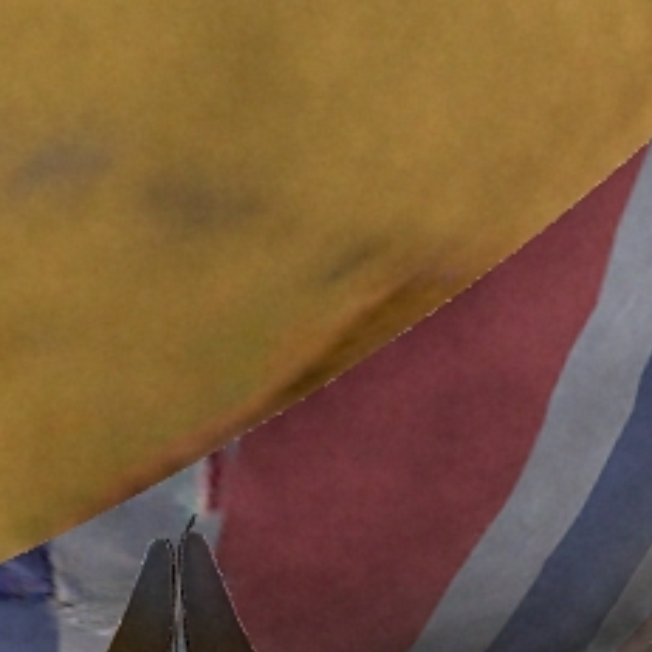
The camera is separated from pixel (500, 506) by 13.6 centimetres.
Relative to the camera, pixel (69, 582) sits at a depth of 11.8 centimetres.
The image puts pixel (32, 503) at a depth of 6.9 centimetres.
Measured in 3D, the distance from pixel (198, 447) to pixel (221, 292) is 2.4 centimetres.
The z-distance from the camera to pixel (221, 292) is 6.0 centimetres.
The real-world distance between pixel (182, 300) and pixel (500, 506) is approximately 11.2 centimetres.
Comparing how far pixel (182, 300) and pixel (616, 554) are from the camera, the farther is pixel (616, 554).
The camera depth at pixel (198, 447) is 7.1 centimetres.
